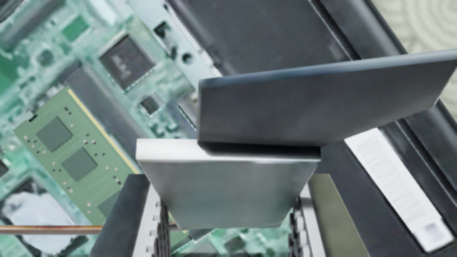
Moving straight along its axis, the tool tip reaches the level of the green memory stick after 6.9 cm.
